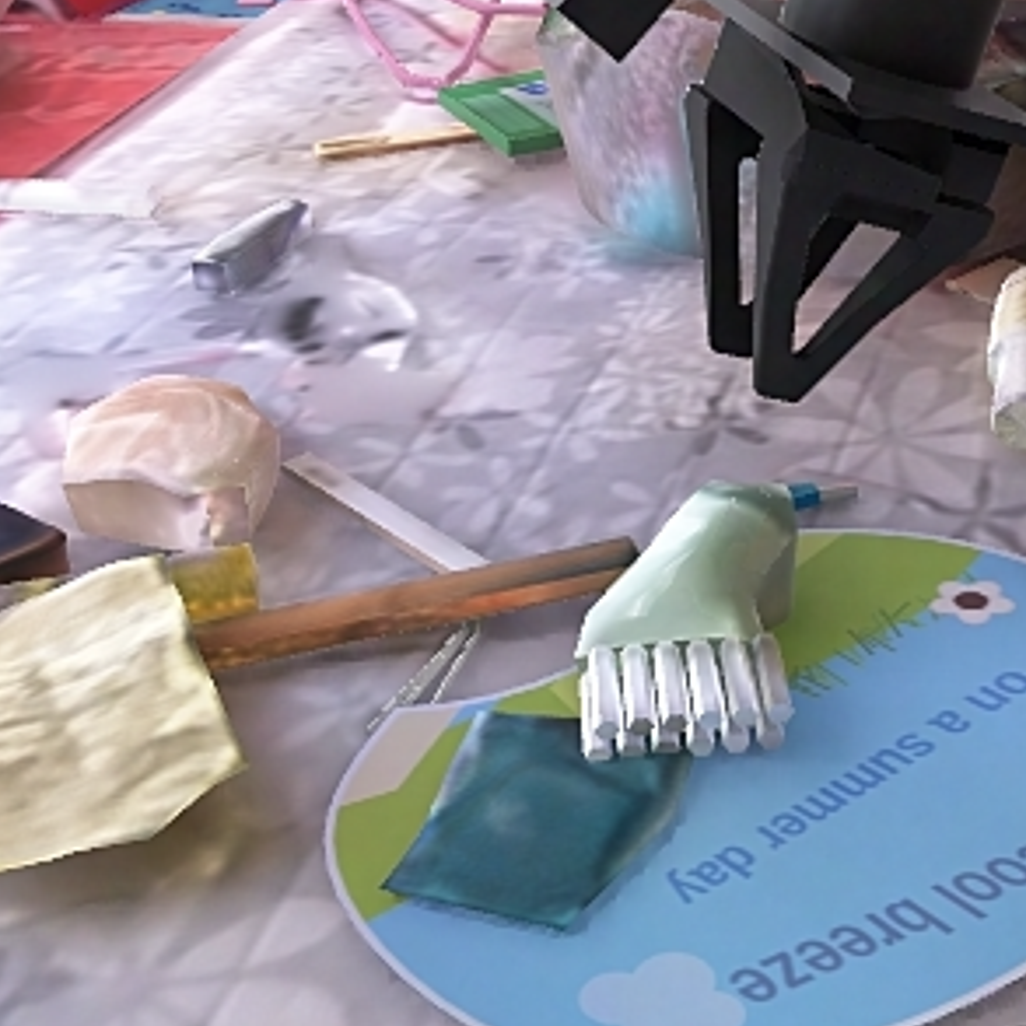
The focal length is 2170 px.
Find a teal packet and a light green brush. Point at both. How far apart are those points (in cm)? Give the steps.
Teal packet: at (488, 849), depth: about 52.2 cm
Light green brush: at (667, 656), depth: about 56.5 cm
Difference across the image: about 6.0 cm
Depth difference = 56.5 - 52.2 = 4.3 cm
Straight-line distance = sqrt(difference across the image^2 + depth difference^2) = sqrt(6.0^2 + 4.3^2) = 7.4 cm
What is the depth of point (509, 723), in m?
0.570
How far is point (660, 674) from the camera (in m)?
0.561
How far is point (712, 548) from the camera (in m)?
0.592
